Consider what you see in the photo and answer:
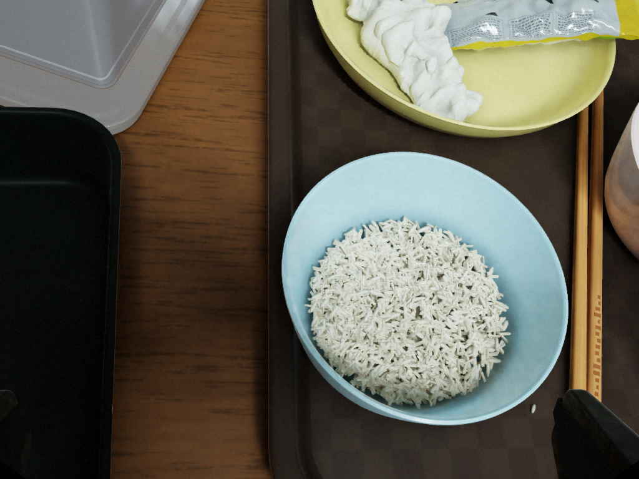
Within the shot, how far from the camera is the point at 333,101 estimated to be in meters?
0.358

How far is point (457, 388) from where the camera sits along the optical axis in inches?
10.57

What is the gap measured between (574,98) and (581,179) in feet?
0.167

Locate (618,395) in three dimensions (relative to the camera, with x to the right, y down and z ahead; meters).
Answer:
(0.144, 0.075, 0.304)

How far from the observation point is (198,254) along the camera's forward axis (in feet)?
1.002

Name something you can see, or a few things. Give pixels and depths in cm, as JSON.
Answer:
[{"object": "rice leftovers", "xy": [375, 325], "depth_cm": 28.0}]

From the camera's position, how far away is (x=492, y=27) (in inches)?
14.36

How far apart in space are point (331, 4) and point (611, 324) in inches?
9.41

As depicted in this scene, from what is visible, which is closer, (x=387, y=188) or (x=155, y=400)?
(x=155, y=400)

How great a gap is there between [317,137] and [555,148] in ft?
0.464

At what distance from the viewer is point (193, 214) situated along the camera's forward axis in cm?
31.5

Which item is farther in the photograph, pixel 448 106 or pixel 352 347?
pixel 448 106

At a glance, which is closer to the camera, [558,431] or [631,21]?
[558,431]

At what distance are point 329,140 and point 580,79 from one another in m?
0.160

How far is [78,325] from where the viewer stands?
277 millimetres

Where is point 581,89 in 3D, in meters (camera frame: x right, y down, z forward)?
(0.153, -0.088, 0.371)

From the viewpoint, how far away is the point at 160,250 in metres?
0.303

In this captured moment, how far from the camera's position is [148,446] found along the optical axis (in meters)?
0.262
